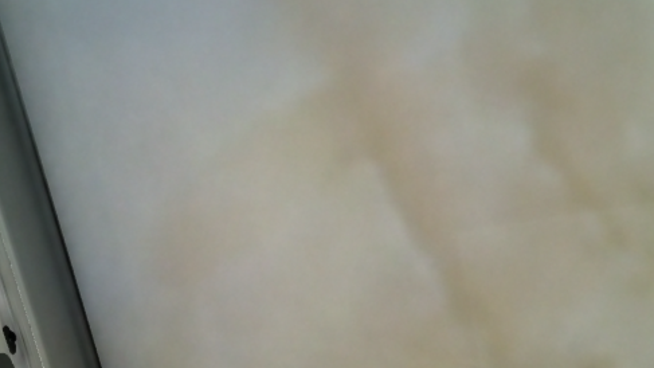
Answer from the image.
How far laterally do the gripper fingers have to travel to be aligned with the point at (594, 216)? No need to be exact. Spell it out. Right three inches.
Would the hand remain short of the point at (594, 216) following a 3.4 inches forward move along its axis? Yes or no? Yes.
